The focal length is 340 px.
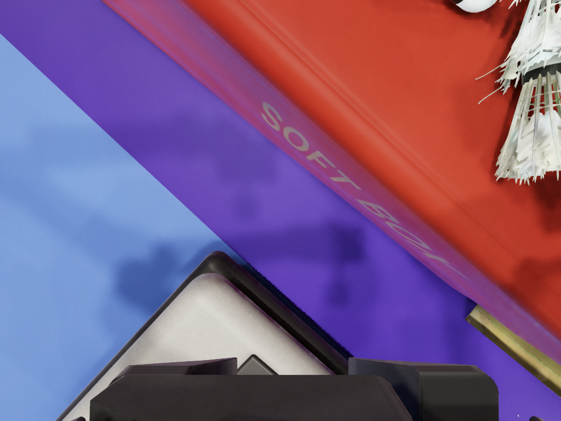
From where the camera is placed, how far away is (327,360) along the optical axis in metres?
0.61

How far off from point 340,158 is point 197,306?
33.3cm

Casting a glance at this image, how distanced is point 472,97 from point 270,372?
0.45m

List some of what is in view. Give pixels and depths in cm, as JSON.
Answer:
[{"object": "white shuttlecock", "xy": [547, 36], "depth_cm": 18.5}]

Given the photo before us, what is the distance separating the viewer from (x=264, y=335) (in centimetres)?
52.0

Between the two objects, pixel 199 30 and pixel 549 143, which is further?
pixel 199 30

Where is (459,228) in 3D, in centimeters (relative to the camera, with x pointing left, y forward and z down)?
(-12.7, 24.3, 1.3)

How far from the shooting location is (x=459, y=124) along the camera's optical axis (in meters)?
0.23

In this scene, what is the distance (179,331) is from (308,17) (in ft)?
1.47

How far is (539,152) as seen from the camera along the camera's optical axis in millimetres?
193

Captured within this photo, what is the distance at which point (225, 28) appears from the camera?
228mm

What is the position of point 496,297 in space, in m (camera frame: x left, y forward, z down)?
(-0.202, 0.320, 0.081)

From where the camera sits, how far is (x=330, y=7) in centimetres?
21.9

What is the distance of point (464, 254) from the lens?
0.835ft

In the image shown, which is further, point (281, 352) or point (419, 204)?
point (281, 352)

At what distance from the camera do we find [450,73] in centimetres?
22.5

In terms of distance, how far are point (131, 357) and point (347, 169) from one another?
1.481 feet

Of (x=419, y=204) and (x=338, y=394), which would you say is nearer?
(x=338, y=394)
